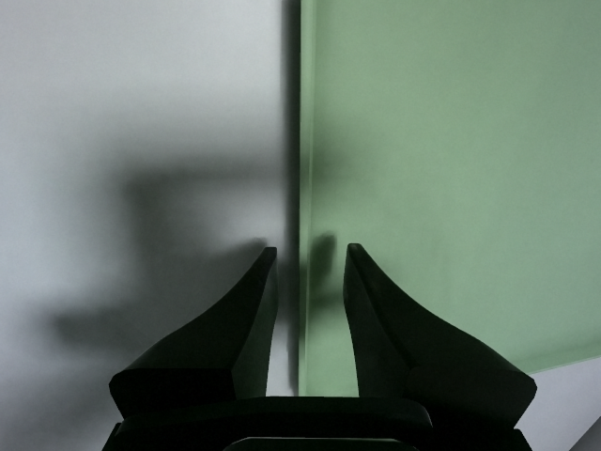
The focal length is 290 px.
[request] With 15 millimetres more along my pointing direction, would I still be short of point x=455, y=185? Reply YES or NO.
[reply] YES
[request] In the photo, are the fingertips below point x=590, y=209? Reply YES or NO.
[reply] YES
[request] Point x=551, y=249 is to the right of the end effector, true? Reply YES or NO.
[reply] YES
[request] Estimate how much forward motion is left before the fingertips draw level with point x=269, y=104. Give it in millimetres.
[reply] 13 millimetres
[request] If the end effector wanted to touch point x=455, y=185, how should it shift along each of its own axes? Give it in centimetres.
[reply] 6.9 centimetres to the right, then 2.2 centimetres up, then 3.2 centimetres forward
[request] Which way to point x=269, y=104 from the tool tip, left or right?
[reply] left
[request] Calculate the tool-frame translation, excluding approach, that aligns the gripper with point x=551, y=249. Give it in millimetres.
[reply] 149 millimetres to the right, then 26 millimetres down
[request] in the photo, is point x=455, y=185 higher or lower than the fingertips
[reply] higher
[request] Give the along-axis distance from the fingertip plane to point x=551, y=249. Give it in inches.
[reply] 2.0 inches
